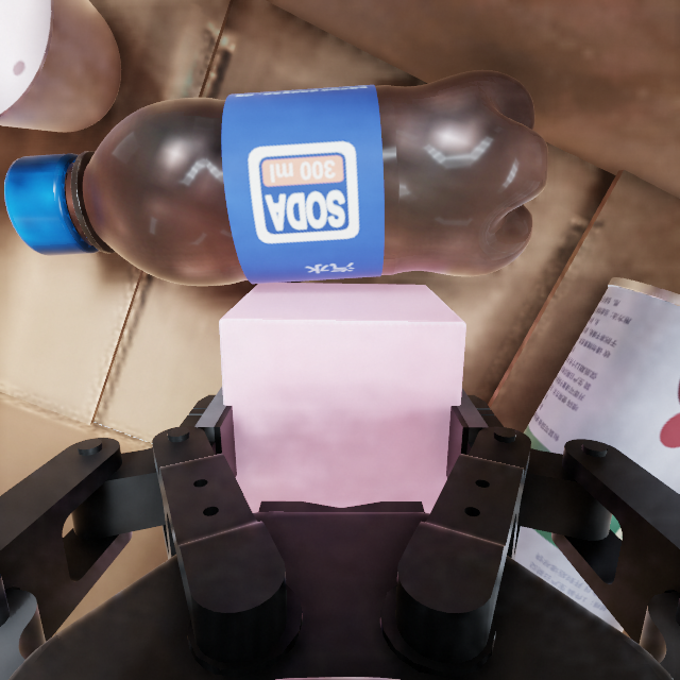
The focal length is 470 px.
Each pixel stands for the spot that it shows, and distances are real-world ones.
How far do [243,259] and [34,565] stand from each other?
0.285 feet

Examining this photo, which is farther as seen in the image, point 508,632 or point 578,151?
point 578,151

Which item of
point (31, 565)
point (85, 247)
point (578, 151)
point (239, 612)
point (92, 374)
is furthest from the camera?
point (92, 374)

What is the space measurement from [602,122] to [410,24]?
0.067m

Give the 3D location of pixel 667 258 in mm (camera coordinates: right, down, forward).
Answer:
(129, -32, 185)

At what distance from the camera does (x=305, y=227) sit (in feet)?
0.423

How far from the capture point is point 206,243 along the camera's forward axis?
0.432 feet

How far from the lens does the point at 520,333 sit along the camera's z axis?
0.199m

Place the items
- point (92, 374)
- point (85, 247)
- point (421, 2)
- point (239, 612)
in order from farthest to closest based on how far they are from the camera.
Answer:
point (92, 374) > point (85, 247) > point (421, 2) > point (239, 612)

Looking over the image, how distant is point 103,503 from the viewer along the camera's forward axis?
10.3 cm

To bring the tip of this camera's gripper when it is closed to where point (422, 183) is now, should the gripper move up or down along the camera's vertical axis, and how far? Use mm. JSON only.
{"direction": "up", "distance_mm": 65}

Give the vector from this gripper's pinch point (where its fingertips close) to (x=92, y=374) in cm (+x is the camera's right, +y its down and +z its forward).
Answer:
(-10.5, -0.8, 4.2)

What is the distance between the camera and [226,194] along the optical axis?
4.90 inches

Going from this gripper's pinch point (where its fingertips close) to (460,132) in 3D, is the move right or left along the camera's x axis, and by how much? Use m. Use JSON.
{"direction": "right", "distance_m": 0.031}

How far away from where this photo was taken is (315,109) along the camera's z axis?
126 millimetres

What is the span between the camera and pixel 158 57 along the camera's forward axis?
16.7 centimetres

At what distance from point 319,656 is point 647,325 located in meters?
0.141

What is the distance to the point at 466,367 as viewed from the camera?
0.203m

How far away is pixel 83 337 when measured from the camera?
0.636 ft

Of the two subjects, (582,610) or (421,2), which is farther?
(421,2)

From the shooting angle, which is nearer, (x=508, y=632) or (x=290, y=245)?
(x=508, y=632)

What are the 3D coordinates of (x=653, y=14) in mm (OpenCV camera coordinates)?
(64, -66, 95)

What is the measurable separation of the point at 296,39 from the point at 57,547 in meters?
0.173

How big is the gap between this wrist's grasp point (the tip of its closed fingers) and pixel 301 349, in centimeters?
3.7

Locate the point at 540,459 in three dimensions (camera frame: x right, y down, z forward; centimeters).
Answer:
(4.8, 2.8, 11.1)

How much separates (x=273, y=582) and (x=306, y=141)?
0.343 feet

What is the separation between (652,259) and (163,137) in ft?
0.597
